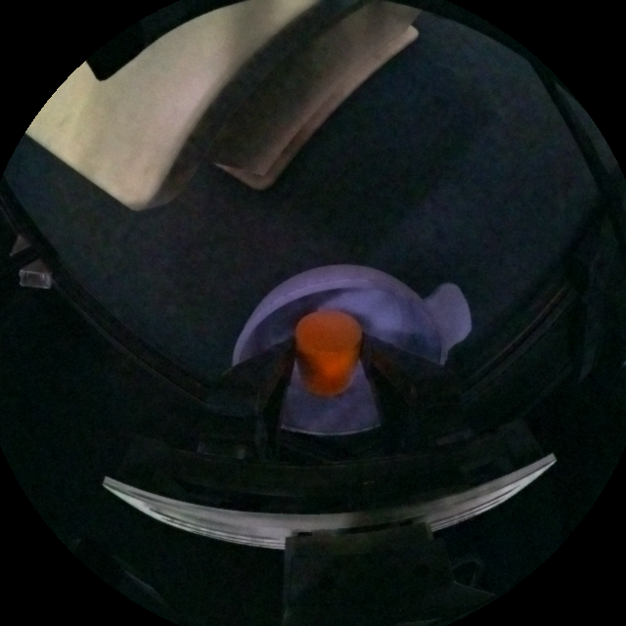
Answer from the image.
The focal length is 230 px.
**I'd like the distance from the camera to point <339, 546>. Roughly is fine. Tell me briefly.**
It's about 1 inch away.

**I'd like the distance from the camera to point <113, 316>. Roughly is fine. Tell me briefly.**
It's about 6 inches away.

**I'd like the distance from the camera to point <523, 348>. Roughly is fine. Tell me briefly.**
It's about 6 inches away.

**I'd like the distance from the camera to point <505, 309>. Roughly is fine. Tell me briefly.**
It's about 6 inches away.

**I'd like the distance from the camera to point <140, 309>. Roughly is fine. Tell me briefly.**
It's about 6 inches away.

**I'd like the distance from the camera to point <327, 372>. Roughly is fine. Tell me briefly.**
It's about 5 inches away.

